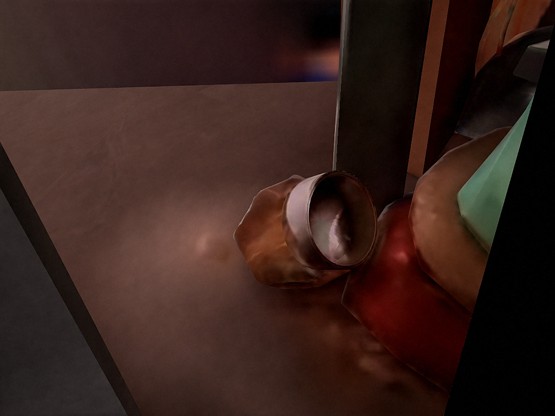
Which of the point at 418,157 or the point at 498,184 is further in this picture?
the point at 418,157

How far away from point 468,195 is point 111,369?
0.30 m

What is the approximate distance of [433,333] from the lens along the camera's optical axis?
359 mm

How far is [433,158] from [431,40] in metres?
0.21

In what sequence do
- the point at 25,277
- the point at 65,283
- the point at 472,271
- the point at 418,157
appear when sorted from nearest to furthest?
the point at 25,277
the point at 65,283
the point at 472,271
the point at 418,157

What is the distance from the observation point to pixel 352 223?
1.450ft

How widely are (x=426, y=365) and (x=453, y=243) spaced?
109mm

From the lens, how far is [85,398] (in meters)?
0.19

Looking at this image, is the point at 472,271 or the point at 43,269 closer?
the point at 43,269

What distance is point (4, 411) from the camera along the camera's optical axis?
17.3 centimetres

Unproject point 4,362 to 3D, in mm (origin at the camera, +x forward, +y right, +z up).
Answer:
(162, -108, -61)

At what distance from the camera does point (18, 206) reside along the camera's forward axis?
14.7 centimetres

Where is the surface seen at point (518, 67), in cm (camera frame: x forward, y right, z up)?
(56.6, 33.5, 19.5)

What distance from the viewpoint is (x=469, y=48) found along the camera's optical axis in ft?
2.27

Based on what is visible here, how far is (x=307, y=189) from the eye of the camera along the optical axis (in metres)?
0.38

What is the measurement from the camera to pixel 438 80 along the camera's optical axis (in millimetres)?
577

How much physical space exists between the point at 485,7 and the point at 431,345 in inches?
24.77
